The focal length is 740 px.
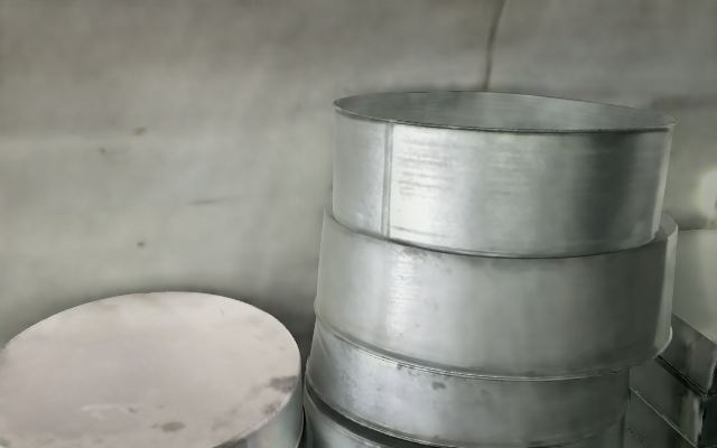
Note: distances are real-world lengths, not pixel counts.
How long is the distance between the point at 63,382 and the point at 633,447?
0.53 meters

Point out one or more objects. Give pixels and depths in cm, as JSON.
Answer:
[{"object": "pan", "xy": [483, 150], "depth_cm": 44.5}]

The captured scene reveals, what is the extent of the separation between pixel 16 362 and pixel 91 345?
54mm

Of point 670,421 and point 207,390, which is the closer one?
point 207,390

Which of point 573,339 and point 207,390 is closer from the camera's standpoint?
point 573,339

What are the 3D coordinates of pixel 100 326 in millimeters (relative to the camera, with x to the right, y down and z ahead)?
(-211, 84, 603)

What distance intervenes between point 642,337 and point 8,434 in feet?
1.43

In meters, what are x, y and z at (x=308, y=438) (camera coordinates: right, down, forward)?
(-0.040, 0.171, 0.587)

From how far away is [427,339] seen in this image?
1.636ft

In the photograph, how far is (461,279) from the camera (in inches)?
19.07

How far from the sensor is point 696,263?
74.4 centimetres

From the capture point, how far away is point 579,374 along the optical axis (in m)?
0.50

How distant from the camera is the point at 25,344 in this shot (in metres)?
0.57

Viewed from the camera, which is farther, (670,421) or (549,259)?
(670,421)

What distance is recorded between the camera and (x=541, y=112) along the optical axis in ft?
2.18

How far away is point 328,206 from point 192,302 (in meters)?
0.16

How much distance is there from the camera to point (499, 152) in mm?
444

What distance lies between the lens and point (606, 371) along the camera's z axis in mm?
507
